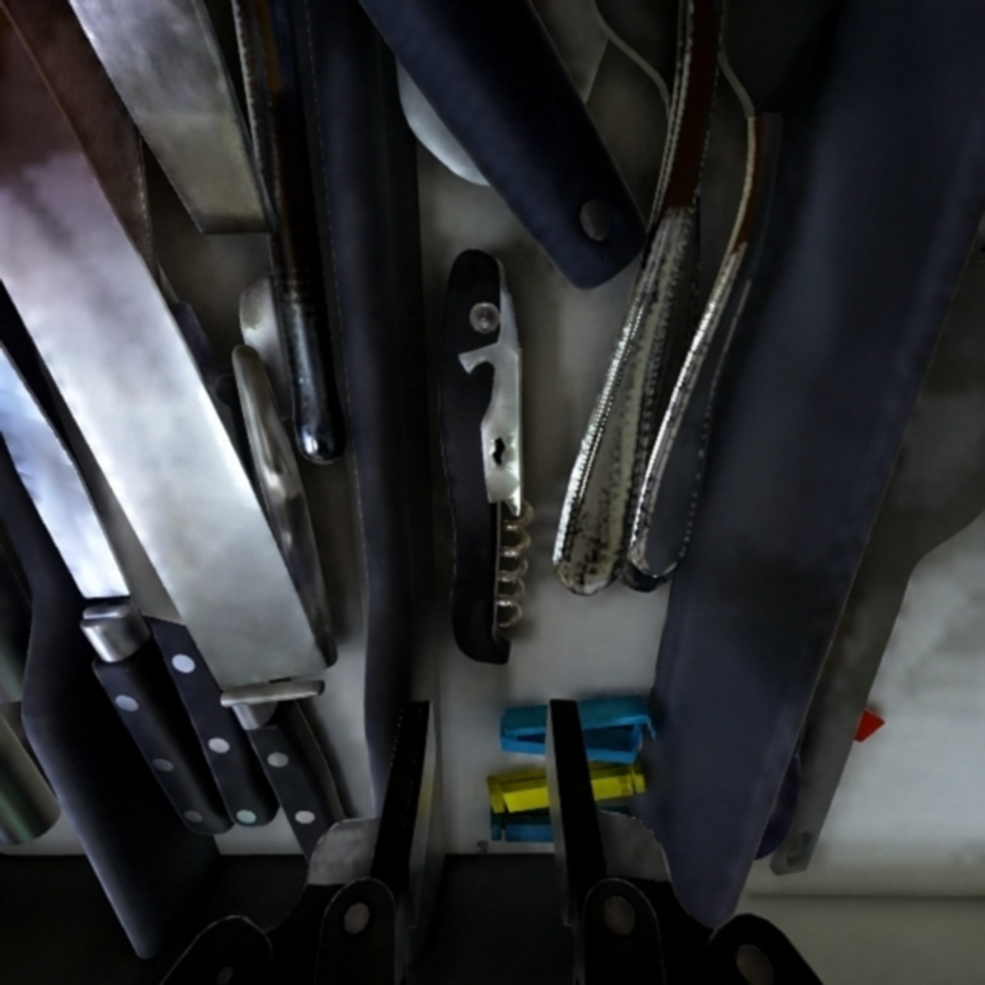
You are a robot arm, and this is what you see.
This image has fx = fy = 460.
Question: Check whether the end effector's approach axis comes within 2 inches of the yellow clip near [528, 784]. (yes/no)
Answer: No.

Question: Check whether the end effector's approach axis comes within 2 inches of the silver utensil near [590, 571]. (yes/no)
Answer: Yes.

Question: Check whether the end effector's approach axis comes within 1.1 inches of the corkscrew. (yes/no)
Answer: No.

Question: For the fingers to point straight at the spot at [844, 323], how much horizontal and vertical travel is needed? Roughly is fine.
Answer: Shift it 3 inches to the right and 4 inches up.

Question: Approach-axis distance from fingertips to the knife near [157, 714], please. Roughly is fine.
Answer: I'd say 1 inch.

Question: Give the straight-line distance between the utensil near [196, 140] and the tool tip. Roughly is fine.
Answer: Something like 6 inches.

